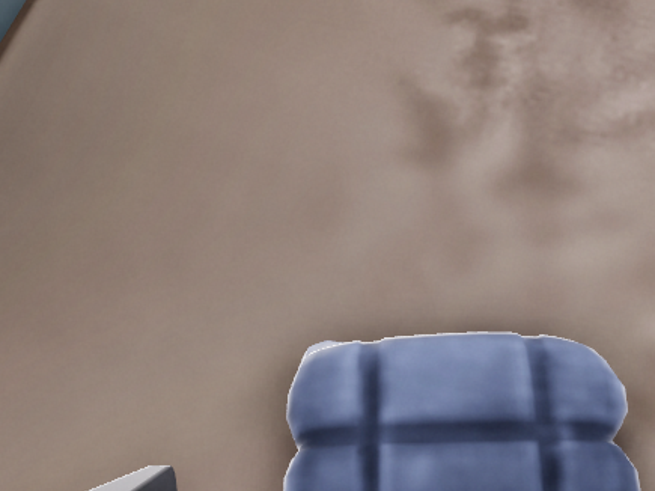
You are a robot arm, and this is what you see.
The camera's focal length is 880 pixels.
- Does the camera see pixel (484, 164) at a greater distance than pixel (553, 359)?
- Yes.
- Give the depth of pixel (191, 351) relative to the camera.
- Roughly 0.15 metres from the viewpoint.
- How distant is pixel (191, 351) from pixel (41, 70)?
- It comes to 0.07 metres.
- Estimate depth: pixel (41, 70).
- Approximately 0.18 metres.
- Could you check which is nearer to the camera, pixel (264, 326) or pixel (169, 59)?
- Pretty sure it's pixel (264, 326).
- How far from the camera would you say pixel (369, 345) is?
- I'd say 0.13 metres.
